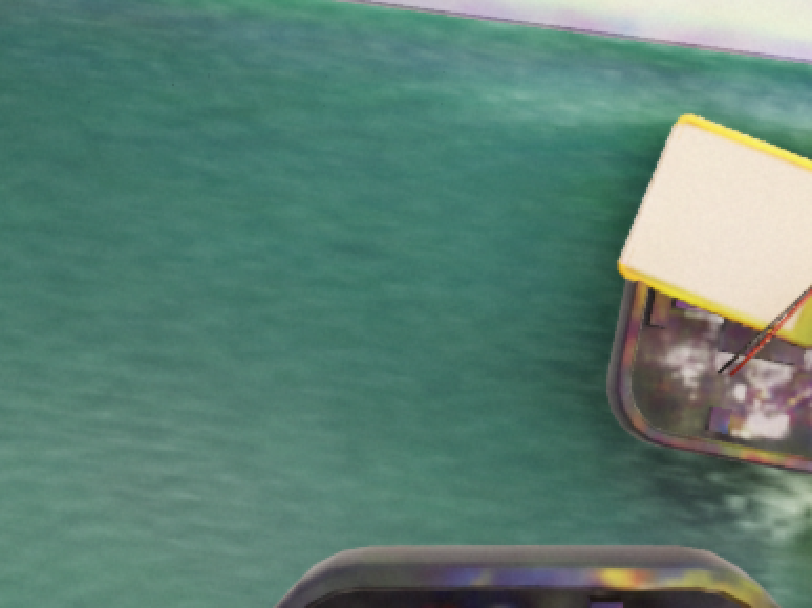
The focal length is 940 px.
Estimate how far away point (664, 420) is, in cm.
15.1
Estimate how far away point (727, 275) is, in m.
0.146
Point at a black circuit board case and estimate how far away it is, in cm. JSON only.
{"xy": [745, 275], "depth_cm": 14.5}
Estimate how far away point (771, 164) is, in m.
0.142
